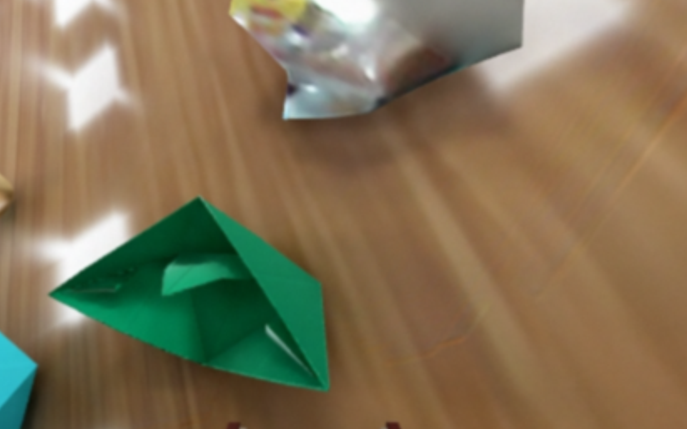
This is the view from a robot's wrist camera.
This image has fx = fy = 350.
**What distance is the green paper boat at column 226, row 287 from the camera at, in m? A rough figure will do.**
about 0.22 m

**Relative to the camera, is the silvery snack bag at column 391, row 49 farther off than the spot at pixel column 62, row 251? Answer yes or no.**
no

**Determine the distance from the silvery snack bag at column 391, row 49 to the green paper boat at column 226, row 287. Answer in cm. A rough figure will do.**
about 17 cm

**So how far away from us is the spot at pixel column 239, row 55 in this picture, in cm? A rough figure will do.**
about 27 cm

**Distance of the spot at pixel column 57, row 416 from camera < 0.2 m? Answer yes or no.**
no

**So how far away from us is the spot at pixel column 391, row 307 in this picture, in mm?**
about 187 mm

